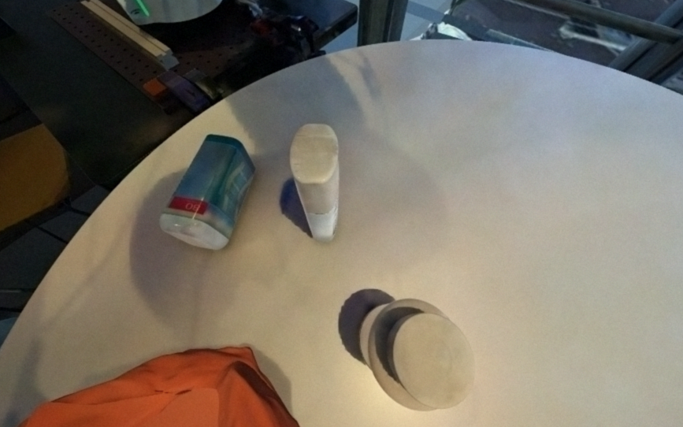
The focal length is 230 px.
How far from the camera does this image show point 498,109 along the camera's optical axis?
0.32 metres

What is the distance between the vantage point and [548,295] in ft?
0.73

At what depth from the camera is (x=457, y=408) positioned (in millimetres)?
190

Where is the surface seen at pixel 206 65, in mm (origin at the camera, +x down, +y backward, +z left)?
(-259, -396, 237)

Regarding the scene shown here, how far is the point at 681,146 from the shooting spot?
0.30 meters

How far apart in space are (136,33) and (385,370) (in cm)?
62.7

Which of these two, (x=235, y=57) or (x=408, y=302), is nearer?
(x=408, y=302)

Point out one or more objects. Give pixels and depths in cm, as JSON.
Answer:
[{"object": "white deodorant stick", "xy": [319, 230], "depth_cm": 20.6}, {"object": "yellow seat", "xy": [24, 190], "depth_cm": 66.1}]

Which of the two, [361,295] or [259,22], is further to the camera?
[259,22]

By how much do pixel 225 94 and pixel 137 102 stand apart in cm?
14.6

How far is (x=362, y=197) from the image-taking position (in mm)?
261

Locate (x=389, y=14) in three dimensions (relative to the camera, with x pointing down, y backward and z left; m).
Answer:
(-1.004, -1.146, -0.240)

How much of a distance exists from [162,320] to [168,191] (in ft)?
0.44

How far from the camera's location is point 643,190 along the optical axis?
10.66 inches

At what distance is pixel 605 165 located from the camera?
0.930ft

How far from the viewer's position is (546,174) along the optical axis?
277mm

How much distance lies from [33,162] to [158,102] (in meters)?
0.77

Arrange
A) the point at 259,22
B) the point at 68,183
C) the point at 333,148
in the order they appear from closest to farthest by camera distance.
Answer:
1. the point at 333,148
2. the point at 259,22
3. the point at 68,183
